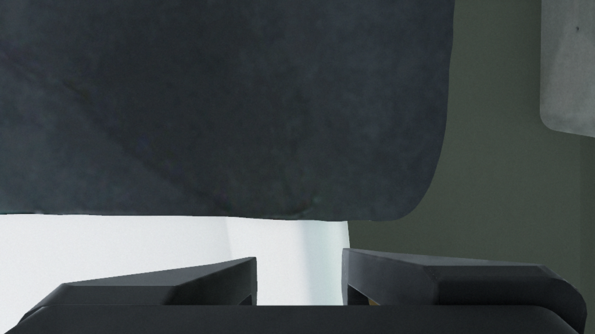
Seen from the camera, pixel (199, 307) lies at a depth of 4.9cm.
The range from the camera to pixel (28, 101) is 19.7cm.
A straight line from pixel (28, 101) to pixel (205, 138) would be 9.0cm long.
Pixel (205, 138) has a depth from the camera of 20.1cm.
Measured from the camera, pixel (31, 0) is 18.8cm away.
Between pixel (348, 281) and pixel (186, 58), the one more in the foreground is pixel (348, 281).
